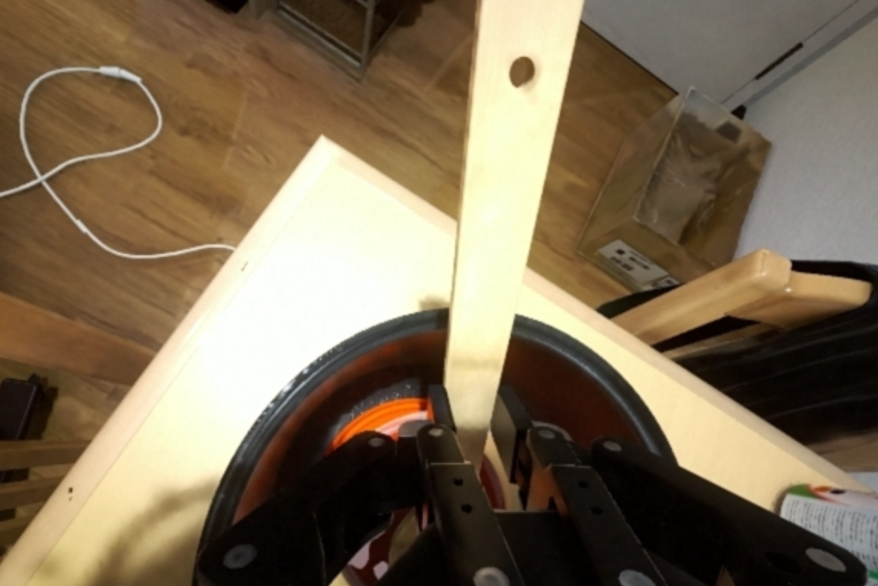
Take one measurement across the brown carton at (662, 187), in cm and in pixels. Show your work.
Actual size: about 43.1 cm
Edges: (613, 164), (742, 224)
Size in the image = sqrt((742 - 613)^2 + (224 - 164)^2) = 142 px
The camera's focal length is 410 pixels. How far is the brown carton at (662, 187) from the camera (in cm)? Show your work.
Depth = focal length * actual size / size in the image = 410 * 43.1 / 142 = 124.4 cm
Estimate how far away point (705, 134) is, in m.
1.322
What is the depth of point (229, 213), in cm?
109.4
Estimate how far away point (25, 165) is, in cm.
99.7
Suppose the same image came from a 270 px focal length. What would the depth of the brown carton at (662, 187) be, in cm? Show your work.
Depth = focal length * actual size / size in the image = 270 * 43.1 / 142 = 82.0 cm
